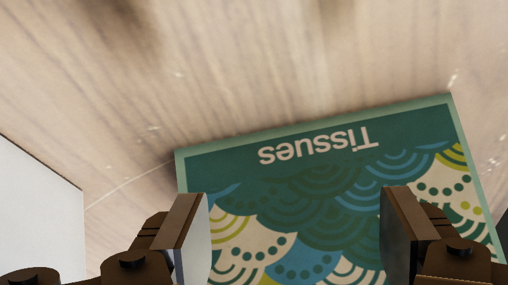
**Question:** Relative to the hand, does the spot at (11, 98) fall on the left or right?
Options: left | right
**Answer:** left

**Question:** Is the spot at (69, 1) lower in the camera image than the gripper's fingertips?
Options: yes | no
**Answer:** no

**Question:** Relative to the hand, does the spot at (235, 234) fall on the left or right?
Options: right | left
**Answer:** left

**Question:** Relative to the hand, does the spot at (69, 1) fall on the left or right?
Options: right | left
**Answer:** left

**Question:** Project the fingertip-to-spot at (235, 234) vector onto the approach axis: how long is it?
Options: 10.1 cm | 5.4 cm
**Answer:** 5.4 cm

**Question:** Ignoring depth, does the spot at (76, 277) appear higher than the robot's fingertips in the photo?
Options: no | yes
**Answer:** no

